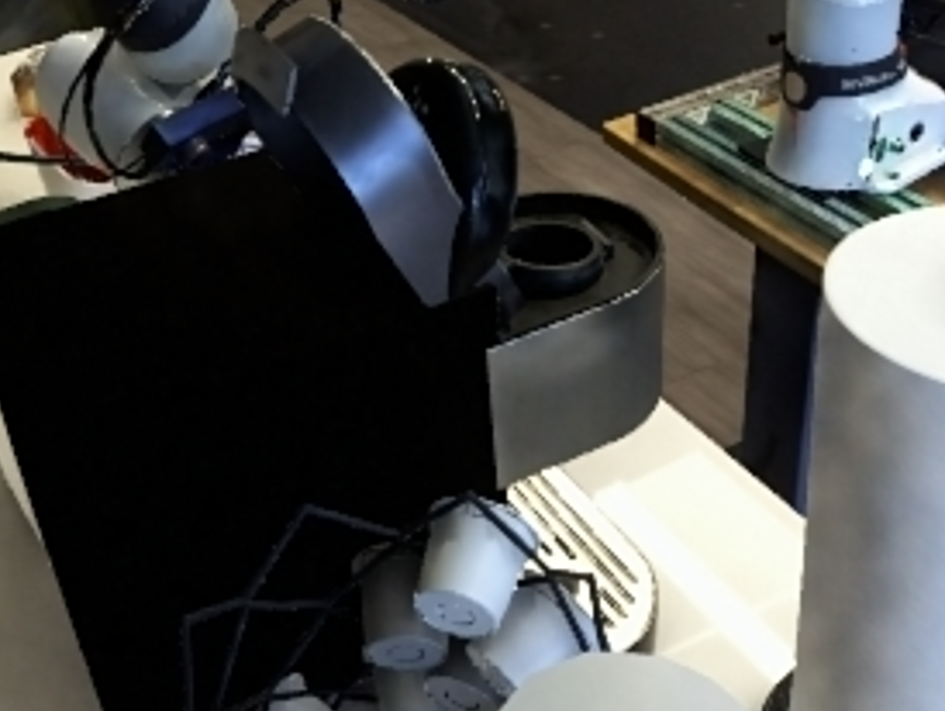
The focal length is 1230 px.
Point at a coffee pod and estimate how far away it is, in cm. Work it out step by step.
Position in the image: (481, 557)
Endpoints: (438, 630), (489, 521)
Apparent size = sqrt((489 - 438)^2 + (630 - 521)^2) = 120 px
Actual size: about 5.5 cm
Distance = focal length * actual size / apparent size = 1230 * 5.5 / 120 = 56.4 cm
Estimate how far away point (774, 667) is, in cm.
74.8
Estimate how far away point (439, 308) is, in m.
0.550
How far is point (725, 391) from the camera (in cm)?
227.7
